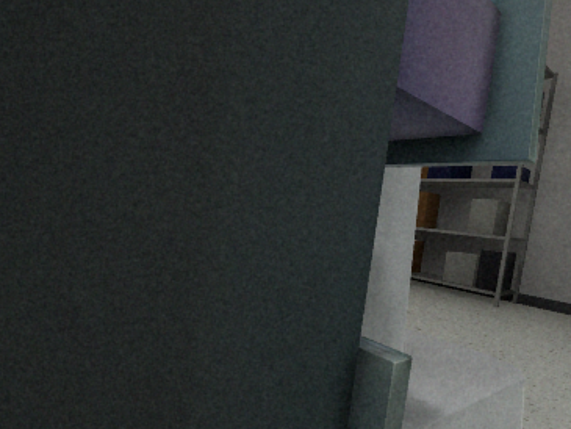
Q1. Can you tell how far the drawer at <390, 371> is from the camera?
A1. 20.7cm

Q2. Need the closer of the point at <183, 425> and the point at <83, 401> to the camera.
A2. the point at <83, 401>

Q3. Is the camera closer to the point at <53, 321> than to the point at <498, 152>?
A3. yep

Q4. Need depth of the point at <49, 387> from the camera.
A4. 11.4cm

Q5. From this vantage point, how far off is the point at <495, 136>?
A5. 37.4cm

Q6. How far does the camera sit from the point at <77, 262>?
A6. 11.8cm

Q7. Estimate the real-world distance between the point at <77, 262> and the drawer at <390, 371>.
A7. 16.8cm

